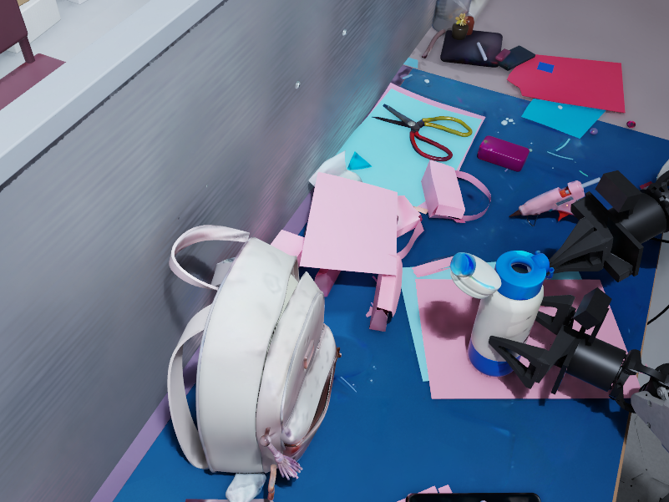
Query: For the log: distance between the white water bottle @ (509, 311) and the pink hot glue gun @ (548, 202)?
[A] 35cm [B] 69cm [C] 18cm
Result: A
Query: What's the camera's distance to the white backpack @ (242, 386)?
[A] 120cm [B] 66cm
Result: B
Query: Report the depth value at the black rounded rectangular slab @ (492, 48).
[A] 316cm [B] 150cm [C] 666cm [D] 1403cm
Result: B
